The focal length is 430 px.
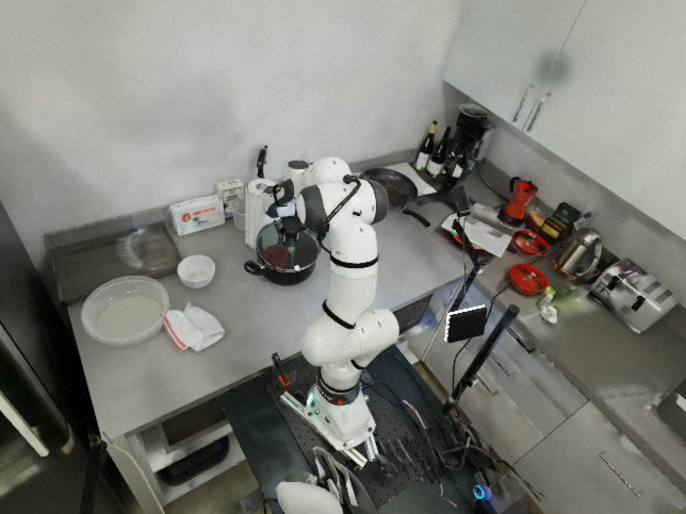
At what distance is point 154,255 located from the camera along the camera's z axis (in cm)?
170.0

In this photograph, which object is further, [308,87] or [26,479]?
[308,87]

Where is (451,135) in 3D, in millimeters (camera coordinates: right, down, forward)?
(643, -720, 2515)

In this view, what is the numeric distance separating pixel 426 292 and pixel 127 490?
5.164 ft

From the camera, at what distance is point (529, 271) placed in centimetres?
190.5

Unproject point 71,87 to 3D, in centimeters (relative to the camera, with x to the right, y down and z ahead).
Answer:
(-81.4, -51.1, 130.0)

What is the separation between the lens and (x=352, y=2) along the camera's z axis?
159.4cm

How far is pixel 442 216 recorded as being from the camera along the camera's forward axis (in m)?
2.149

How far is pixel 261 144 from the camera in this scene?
1819 millimetres

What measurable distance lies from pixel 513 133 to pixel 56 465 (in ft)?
7.578

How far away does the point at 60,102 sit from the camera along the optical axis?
4.302 ft

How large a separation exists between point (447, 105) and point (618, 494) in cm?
190.5

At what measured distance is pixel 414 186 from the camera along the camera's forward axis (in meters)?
2.203

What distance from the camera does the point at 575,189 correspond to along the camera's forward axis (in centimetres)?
202.8

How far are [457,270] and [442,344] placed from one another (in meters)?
0.544

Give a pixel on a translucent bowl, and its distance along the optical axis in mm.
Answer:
(131, 305), 1512 mm

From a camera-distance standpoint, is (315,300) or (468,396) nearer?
(315,300)

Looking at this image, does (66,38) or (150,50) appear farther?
(150,50)
